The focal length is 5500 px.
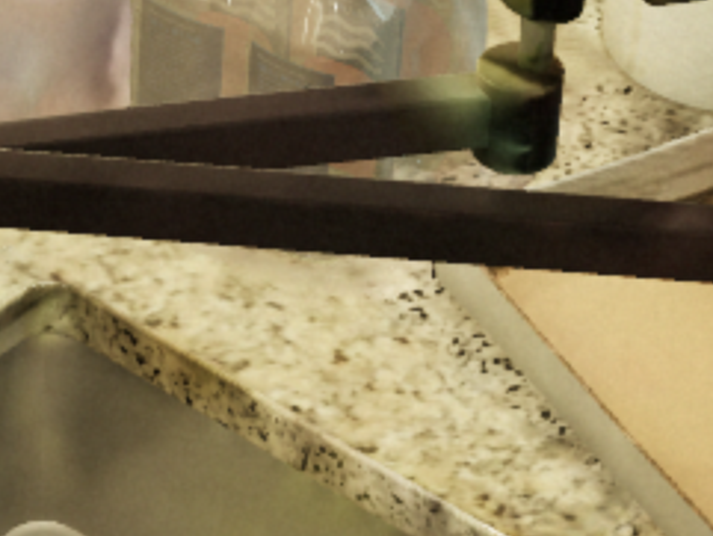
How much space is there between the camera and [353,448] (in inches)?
100.70

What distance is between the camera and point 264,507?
262.7 centimetres

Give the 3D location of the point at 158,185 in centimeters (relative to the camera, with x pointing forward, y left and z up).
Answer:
(191.1, 6.9, 2.9)

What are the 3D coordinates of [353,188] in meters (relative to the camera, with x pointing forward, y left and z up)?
(1.911, 0.001, 0.028)

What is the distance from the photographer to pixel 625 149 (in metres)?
2.745

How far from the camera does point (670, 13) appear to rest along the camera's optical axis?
274.6cm

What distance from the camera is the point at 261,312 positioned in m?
2.630

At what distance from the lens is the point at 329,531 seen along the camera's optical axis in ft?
8.542

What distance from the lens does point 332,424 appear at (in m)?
2.570

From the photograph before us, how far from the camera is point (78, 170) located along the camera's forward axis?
191.7 cm

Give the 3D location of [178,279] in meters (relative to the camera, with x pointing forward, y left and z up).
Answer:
(2.646, 0.085, -0.006)

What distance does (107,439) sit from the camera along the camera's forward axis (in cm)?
268.0
